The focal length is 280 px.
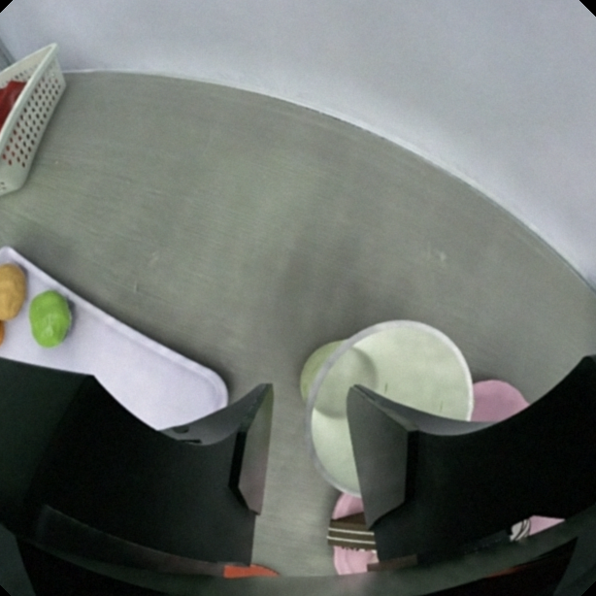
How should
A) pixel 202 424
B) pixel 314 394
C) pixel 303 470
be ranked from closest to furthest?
1. pixel 202 424
2. pixel 314 394
3. pixel 303 470

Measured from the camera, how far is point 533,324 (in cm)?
25.6

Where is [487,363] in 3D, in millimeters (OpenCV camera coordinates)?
(195, 67, 242)

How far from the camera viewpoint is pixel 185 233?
0.739 feet

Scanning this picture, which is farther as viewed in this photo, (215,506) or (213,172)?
(213,172)

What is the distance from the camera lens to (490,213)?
10.50 inches

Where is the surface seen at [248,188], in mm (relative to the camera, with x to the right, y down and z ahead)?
(-44, -97, 236)

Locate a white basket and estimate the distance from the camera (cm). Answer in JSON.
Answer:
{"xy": [15, 178], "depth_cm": 19.0}

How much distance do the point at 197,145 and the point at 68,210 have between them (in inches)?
5.94

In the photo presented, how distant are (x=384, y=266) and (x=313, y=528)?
0.252 metres

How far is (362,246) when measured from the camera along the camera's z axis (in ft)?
0.790

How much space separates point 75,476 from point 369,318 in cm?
23.4

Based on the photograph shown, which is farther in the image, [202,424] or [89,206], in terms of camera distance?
[89,206]

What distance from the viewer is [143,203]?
0.735 feet

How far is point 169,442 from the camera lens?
2.7cm

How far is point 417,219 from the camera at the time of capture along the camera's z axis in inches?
9.91

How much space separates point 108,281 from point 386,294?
24.6 centimetres

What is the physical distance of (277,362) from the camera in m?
0.220
